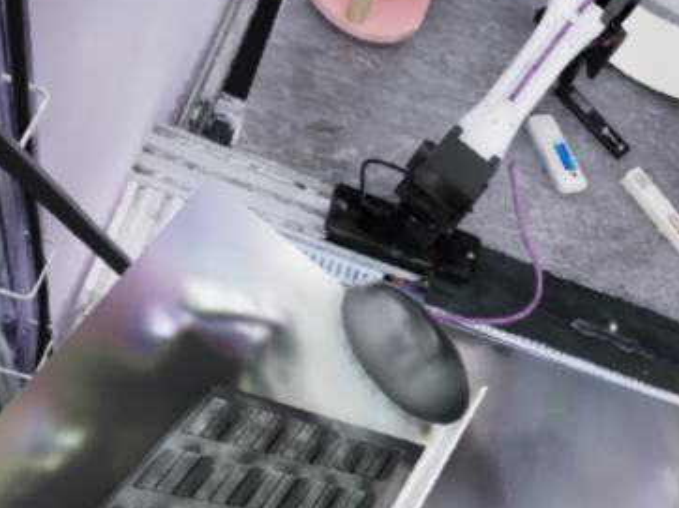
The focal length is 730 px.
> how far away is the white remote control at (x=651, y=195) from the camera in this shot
approx. 42.4in
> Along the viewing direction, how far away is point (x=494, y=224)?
approx. 38.5in
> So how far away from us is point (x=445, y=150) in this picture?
approx. 30.8in
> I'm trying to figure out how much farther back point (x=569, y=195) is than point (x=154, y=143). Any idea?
approx. 6.9in
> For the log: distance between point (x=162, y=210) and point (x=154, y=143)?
approx. 3.4in
